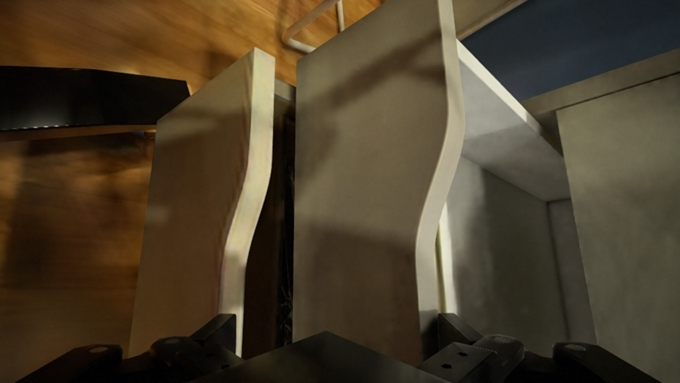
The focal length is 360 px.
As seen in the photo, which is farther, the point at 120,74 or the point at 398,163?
the point at 120,74

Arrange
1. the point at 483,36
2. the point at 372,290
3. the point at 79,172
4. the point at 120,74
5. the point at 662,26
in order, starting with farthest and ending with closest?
the point at 483,36
the point at 662,26
the point at 79,172
the point at 120,74
the point at 372,290

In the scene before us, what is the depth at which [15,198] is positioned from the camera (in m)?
0.487

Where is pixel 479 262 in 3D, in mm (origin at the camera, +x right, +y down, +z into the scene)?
(139, 71, 363)

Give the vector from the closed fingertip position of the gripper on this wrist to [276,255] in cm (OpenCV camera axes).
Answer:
(-4.1, -2.2, 7.2)

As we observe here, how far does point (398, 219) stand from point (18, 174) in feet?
1.873

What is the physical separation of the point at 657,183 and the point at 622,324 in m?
0.102

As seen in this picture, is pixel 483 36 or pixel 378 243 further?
pixel 483 36

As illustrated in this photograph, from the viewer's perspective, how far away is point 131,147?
60.6cm

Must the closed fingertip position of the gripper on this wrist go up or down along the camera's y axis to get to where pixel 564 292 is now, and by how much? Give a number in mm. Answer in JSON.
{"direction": "down", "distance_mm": 92}

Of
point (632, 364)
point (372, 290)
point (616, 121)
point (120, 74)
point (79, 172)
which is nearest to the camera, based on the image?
point (372, 290)

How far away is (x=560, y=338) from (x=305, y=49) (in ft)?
2.707

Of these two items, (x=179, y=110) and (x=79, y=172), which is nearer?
(x=179, y=110)

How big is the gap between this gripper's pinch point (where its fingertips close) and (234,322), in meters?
0.046

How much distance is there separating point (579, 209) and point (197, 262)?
284 mm

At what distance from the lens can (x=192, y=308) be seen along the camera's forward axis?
212 millimetres

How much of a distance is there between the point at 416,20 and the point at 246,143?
0.359ft

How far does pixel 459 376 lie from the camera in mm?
75

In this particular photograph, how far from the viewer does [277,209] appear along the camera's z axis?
0.813ft

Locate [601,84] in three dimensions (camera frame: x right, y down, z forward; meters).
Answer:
(0.209, -0.086, 0.291)

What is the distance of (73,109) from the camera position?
0.417 m

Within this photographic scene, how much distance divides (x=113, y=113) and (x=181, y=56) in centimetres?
30.2

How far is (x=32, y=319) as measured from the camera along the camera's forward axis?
478 mm

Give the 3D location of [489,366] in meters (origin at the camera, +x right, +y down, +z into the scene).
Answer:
(0.035, 0.040, 0.084)

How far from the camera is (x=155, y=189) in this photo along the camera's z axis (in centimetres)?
28.5

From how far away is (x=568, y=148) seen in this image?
11.77 inches

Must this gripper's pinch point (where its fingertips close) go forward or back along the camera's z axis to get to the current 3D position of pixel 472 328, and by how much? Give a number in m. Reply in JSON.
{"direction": "back", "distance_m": 0.037}
